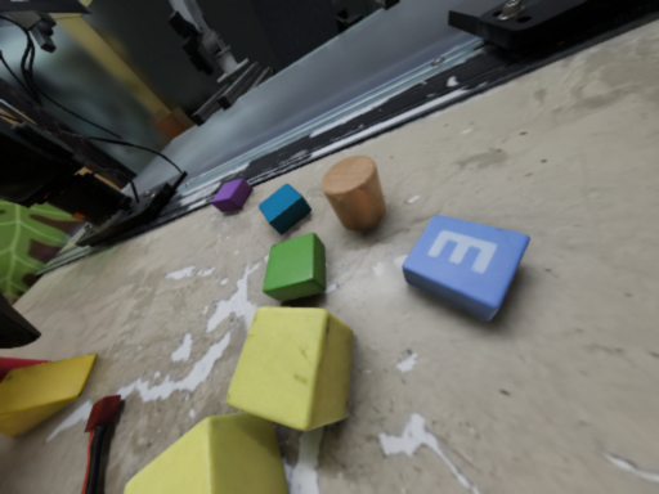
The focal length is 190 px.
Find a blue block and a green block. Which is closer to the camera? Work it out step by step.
Blue block: at (282, 205), depth ≈ 13.3 cm
Green block: at (305, 273), depth ≈ 9.0 cm
Depths: 9.0 < 13.3
Closer: green block
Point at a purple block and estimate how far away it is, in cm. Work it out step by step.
Position in the image: (240, 194)
Endpoints: (221, 211), (244, 180)
Apparent span = √((244 − 221)² + (211 − 180)²) = 39 px
Physical span ≈ 3.9 cm
Depth = focal length × physical span / apparent span = 190 × 3.9 / 39 = 19.0 cm
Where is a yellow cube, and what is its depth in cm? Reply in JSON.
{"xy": [303, 387], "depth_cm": 5.0}
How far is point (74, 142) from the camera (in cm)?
48.3
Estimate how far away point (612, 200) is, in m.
0.071
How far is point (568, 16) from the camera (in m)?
0.118
